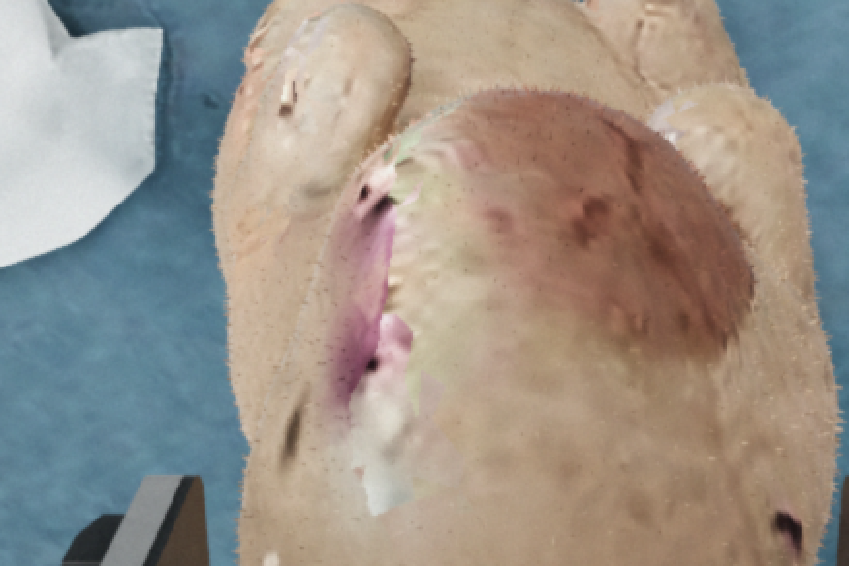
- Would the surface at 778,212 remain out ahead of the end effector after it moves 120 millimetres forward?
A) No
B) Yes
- A
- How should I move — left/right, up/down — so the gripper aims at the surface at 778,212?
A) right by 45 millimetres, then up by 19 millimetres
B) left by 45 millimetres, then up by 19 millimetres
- A
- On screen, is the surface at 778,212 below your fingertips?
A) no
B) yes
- A
